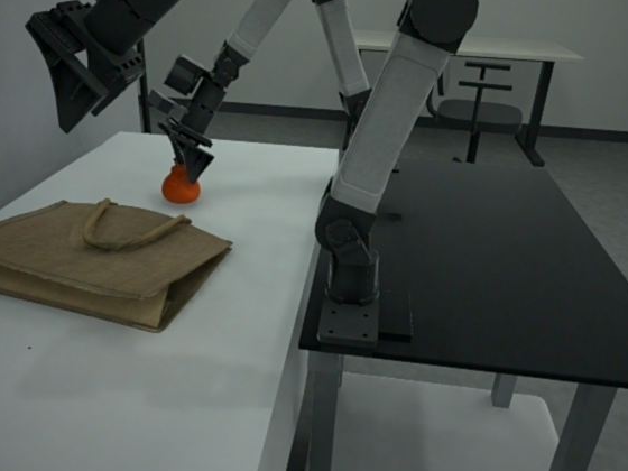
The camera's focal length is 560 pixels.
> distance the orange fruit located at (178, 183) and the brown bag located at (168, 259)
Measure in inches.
12.2 in.
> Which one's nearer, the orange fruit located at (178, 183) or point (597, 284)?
Point (597, 284).
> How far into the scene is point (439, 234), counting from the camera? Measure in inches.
38.6 in.
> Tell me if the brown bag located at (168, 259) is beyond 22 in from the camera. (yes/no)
Yes.
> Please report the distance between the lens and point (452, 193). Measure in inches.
45.4 in.
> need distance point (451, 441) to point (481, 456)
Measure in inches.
2.8 in.
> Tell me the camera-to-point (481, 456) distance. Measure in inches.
49.9 in.
